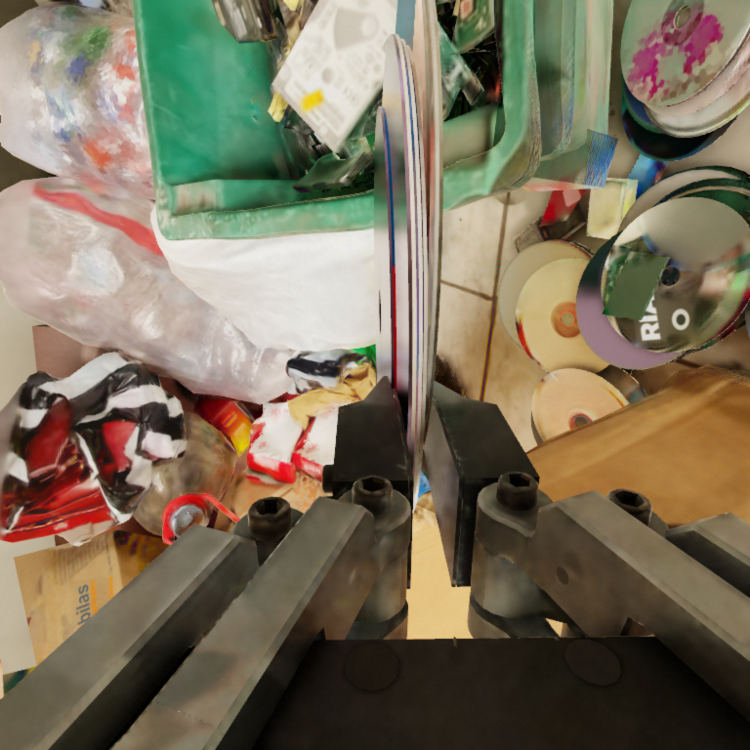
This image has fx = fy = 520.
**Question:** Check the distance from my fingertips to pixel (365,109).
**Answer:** About 26.9cm

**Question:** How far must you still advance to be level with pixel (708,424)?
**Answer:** About 17.7cm

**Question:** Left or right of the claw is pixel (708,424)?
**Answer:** Right

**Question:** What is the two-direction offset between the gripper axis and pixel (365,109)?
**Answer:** 0.6cm left, then 9.0cm up

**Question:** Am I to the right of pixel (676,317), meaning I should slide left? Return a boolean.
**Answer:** False

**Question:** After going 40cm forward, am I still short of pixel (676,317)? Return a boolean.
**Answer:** False

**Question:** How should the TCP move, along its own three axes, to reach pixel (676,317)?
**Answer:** 23.3cm right, then 5.3cm down, then 25.8cm forward

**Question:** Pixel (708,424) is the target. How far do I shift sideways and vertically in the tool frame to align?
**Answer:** 21.9cm right, then 10.4cm down

